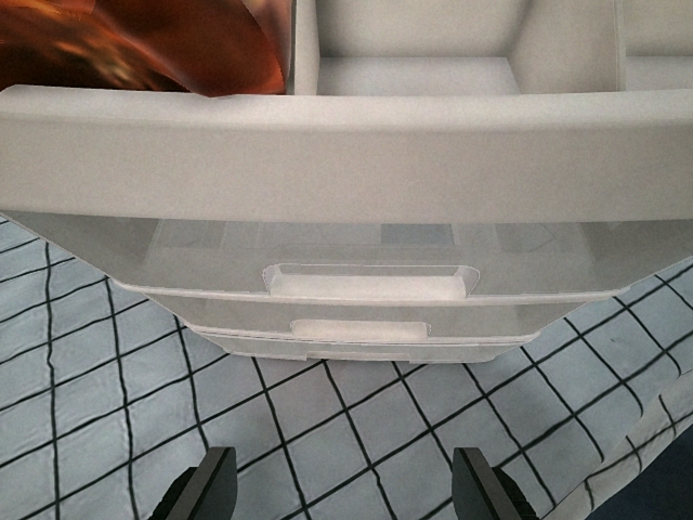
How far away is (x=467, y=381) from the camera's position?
225mm

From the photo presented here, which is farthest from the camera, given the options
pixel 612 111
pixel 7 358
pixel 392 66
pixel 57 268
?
pixel 57 268

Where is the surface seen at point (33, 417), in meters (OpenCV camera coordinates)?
(-0.229, 0.115, 0.218)

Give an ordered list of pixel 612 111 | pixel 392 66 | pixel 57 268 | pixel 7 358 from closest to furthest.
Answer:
pixel 612 111
pixel 392 66
pixel 7 358
pixel 57 268

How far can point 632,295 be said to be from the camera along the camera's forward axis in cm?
25.0

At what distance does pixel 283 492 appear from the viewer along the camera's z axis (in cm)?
19.6

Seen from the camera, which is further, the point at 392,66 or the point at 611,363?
the point at 611,363

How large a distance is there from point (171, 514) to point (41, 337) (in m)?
0.271

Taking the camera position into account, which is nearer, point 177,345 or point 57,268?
point 177,345

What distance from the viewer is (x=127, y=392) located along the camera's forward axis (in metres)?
0.226

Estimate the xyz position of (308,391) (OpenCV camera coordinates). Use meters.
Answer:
(-0.029, 0.099, 0.225)

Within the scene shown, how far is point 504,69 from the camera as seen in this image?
0.089 meters

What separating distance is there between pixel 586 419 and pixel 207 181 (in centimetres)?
28.1

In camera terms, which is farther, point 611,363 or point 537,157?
point 611,363

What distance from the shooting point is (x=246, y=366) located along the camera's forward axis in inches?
9.07

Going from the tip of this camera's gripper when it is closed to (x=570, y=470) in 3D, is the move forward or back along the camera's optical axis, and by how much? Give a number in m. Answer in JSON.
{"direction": "forward", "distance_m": 0.101}

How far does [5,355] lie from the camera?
23.8 cm

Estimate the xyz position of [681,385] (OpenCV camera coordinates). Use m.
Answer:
(0.281, 0.105, 0.251)

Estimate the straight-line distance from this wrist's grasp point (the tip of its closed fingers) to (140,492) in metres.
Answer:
0.183

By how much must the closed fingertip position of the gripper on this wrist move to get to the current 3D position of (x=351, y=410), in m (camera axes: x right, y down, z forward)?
(0.004, 0.041, 0.121)

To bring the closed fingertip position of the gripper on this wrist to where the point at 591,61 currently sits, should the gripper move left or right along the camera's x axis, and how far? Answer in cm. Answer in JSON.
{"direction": "right", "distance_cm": 4.9}

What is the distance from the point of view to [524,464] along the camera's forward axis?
0.658 feet

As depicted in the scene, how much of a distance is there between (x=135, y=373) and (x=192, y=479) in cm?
19.6

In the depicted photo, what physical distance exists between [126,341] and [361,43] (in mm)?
273

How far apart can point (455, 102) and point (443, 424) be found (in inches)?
8.75

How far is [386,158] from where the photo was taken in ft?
0.182
